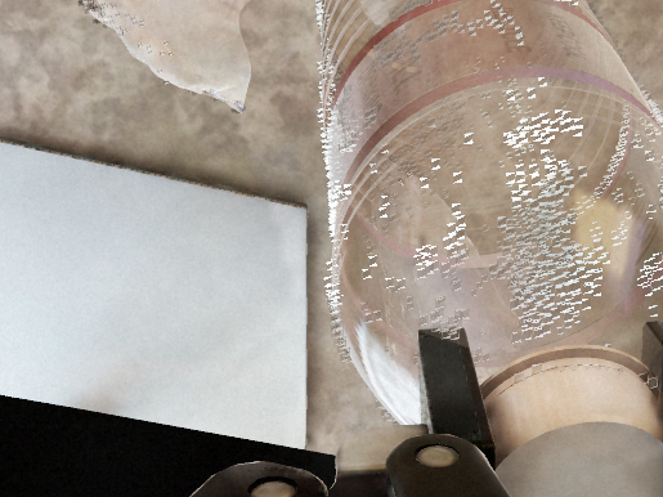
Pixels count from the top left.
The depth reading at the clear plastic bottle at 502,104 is 177 mm.
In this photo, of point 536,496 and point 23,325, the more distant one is point 23,325.
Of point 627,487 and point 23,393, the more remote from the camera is point 23,393.
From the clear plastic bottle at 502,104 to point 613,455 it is 58 mm.
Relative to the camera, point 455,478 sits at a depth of 120 mm.
